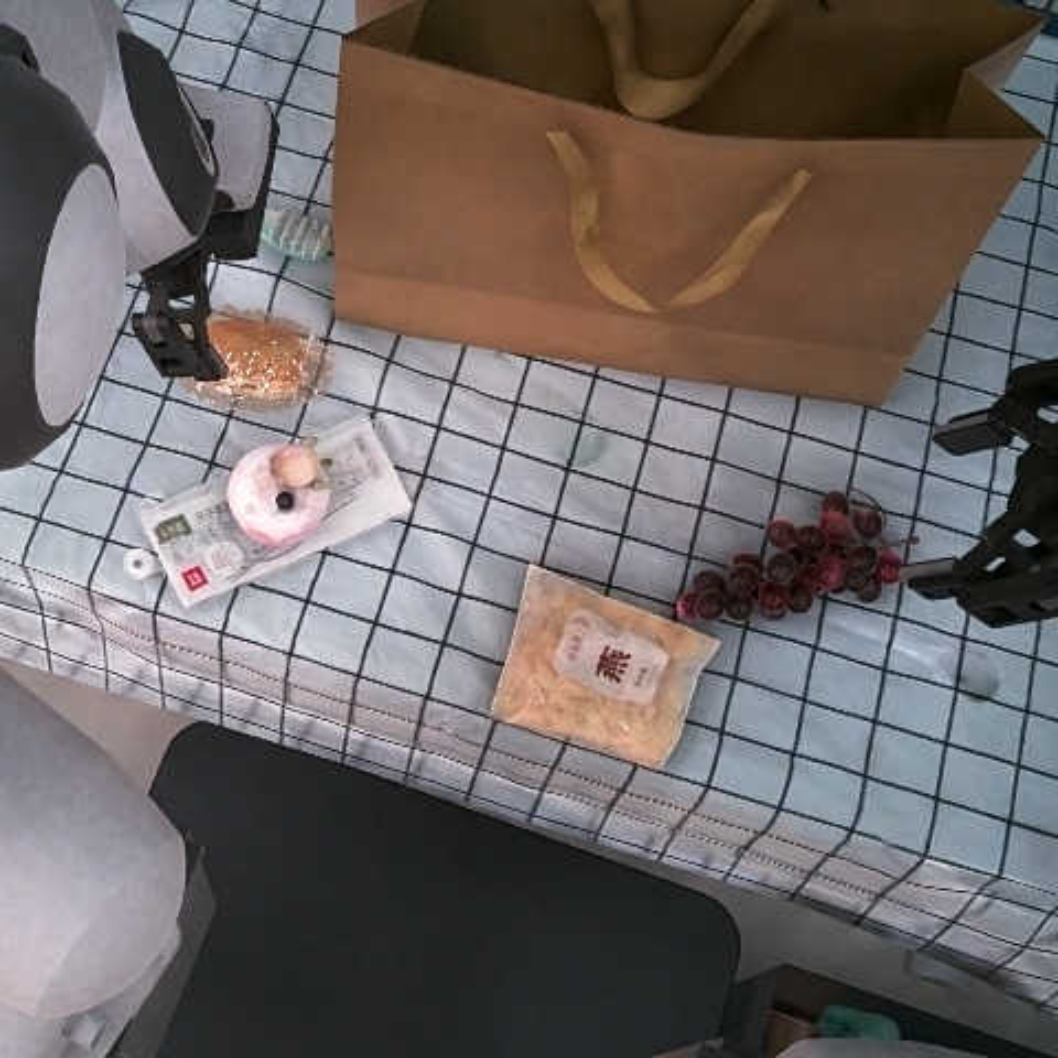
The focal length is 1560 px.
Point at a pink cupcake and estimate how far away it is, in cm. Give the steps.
Pixel: (270, 512)
Edges: (273, 443), (294, 544)
Span in the image = √((294 - 273)² + (544 - 443)²) = 103 px
True span ≈ 7.0 cm
Distance = focal length · true span / span in the image = 1560 · 7.0 / 103 = 106.0 cm
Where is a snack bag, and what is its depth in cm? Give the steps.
Pixel: (620, 666)
Edges: (511, 641), (687, 713)
Span in the image = √((687 - 511)² + (713 - 641)²) = 190 px
True span ≈ 12.3 cm
Distance = focal length · true span / span in the image = 1560 · 12.3 / 190 = 101.0 cm
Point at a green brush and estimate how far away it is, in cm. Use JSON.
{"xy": [281, 234], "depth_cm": 116.3}
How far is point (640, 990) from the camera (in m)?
1.516
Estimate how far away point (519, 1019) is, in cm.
150.3
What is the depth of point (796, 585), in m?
1.051
